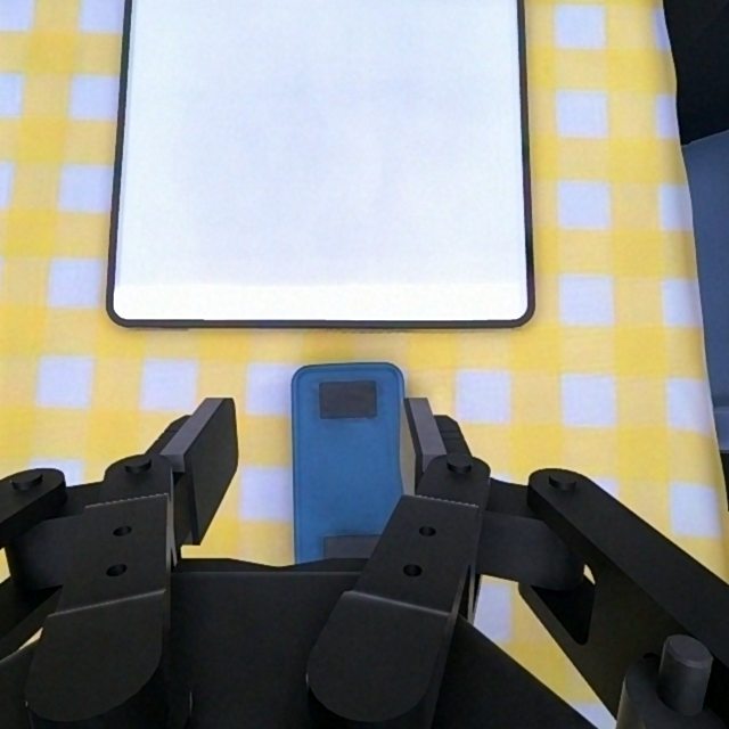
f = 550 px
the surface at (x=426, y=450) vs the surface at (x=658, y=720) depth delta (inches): 2.1
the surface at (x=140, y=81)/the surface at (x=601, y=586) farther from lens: surface at (x=140, y=81)
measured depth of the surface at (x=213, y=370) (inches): 11.6
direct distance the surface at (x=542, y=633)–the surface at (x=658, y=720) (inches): 9.4
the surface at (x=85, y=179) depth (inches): 12.2
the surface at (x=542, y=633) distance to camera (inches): 10.9
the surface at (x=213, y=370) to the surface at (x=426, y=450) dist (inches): 8.0
